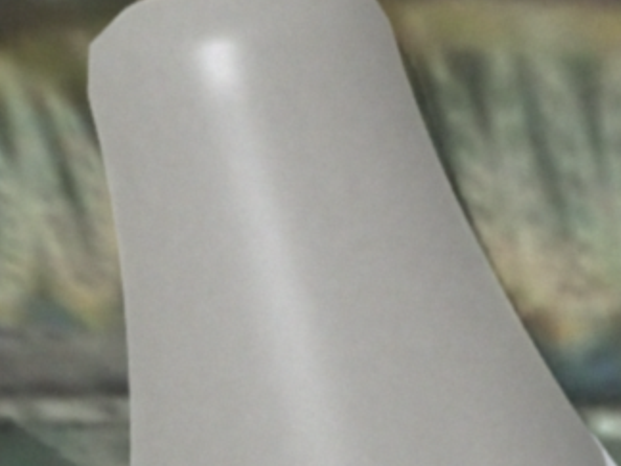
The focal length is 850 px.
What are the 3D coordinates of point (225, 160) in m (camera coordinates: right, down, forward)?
(-0.010, -0.008, 0.101)

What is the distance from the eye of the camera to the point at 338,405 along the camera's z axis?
3.86 inches

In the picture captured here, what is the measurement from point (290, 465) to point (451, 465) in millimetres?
19

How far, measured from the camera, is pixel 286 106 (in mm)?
100

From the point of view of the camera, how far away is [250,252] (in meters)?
0.100

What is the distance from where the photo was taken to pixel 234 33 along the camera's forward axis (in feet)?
0.327

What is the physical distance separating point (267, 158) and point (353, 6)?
23mm

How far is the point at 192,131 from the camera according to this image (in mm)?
101

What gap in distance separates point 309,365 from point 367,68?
0.121ft

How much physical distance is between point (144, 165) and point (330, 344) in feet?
0.101

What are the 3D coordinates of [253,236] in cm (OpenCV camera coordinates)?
(-0.6, 0.0, 10.0)

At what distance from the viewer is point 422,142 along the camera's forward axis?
112mm

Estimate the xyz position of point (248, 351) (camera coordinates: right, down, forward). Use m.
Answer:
(-0.007, 0.014, 0.100)

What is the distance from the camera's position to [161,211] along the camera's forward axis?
0.105m

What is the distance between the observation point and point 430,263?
0.344 feet

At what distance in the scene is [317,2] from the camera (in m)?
0.103

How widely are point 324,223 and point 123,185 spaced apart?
0.088ft
